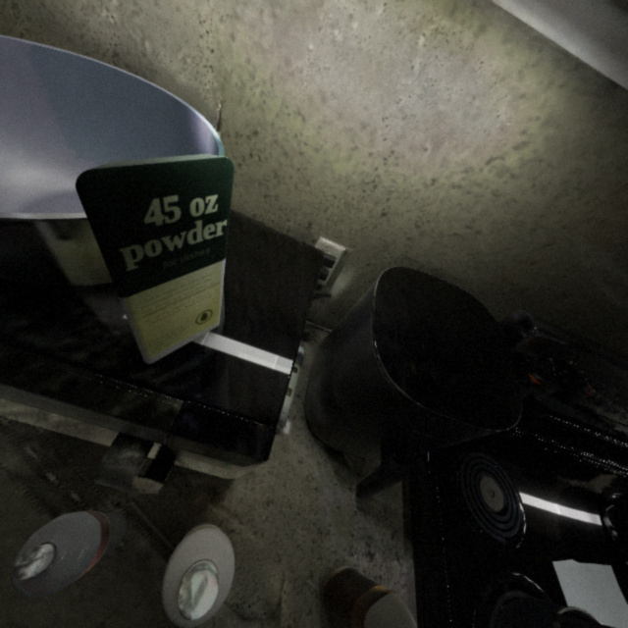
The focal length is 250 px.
Are the camera and the yellow green container at [164, 269] separated by more than 3 inches?
=> yes
Along the viewing direction, how far away is the black air fryer at [387, 402]?
=> about 13.1 inches
Between point [444, 194] and point [494, 327], which is at greater depth?
=> point [494, 327]
Looking at this photo, what's the depth of point [149, 4]?
=> about 11.3 inches
Point [113, 351] or point [507, 180]: which one is farther away from the camera?
=> point [507, 180]
Find the distance between point [502, 169] and the camera.
=> about 13.5 inches
